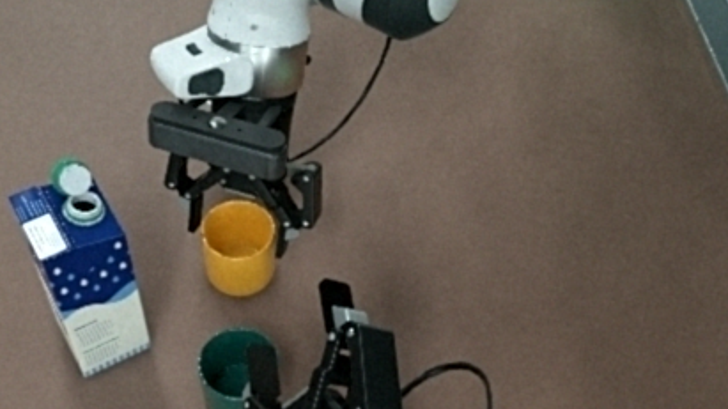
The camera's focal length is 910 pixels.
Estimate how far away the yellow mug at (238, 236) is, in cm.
92.0
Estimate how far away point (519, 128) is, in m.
1.070
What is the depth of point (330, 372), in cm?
53.5
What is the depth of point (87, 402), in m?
0.860
